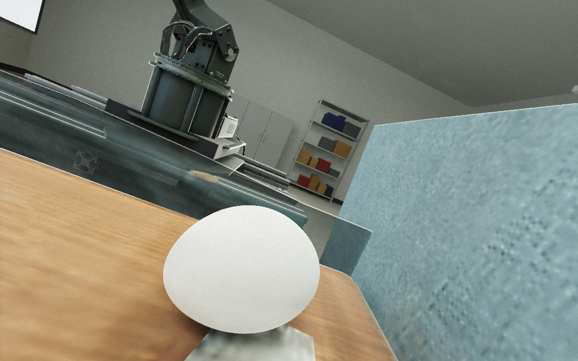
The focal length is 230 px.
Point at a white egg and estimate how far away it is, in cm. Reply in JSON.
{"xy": [220, 271], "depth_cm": 6.3}
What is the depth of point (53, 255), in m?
0.081
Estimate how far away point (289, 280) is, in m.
0.069
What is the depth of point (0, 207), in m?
0.092
